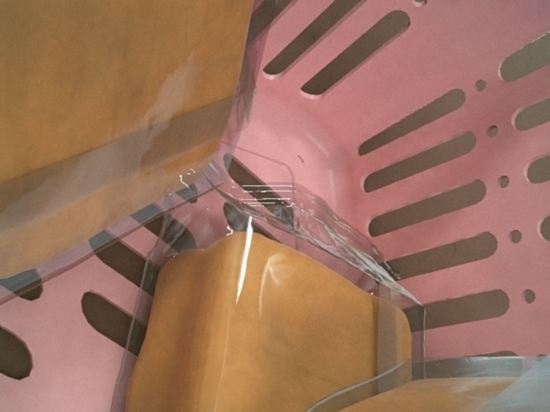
Depth of the spot at pixel <2, 341> from the viewer in m?
=> 0.128
Depth reading at the spot at pixel <373, 78> in m?
=> 0.200
Now find how far the spot at pixel <351, 125> is from the spot at pixel <406, 197>. [m]
=> 0.039
Kindly provide the distance between the spot at pixel <308, 107> and the spot at pixel <2, 341>. [m]
=> 0.136
